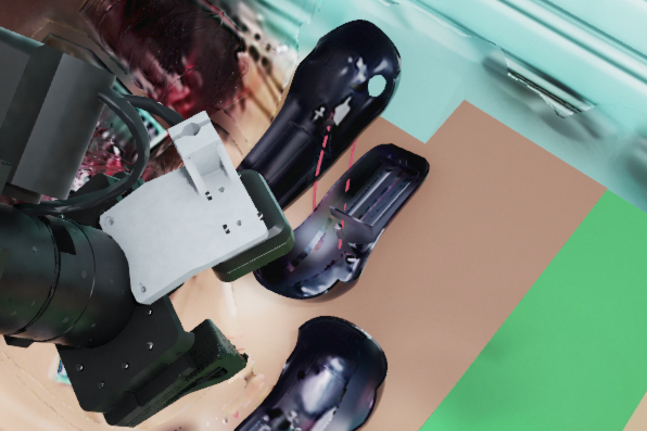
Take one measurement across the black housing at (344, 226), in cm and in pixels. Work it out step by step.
Physical size ≈ 13.4 cm
Edge pixels: (288, 298), (405, 149)
Apparent size = sqrt((405 - 288)^2 + (298 - 149)^2) = 189 px
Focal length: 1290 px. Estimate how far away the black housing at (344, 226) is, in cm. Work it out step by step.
Distance = focal length * physical size / apparent size = 1290 * 13.4 / 189 = 91.5 cm
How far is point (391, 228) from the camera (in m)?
0.87
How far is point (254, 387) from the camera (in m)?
0.83
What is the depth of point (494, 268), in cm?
84.7
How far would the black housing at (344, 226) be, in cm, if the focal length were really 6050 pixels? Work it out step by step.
Distance = focal length * physical size / apparent size = 6050 * 13.4 / 189 = 428.9 cm
